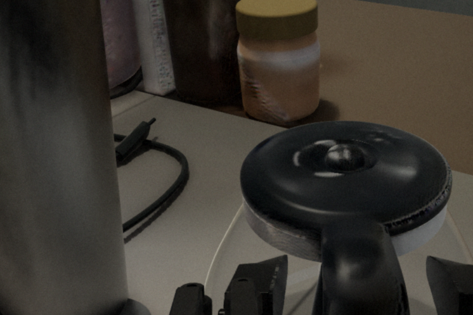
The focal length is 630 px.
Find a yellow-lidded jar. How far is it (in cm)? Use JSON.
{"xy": [296, 64], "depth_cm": 60.4}
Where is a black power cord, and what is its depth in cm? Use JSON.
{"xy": [135, 137], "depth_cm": 56.5}
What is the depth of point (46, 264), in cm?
30.4
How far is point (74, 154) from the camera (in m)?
0.288
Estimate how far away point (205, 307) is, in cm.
16.0
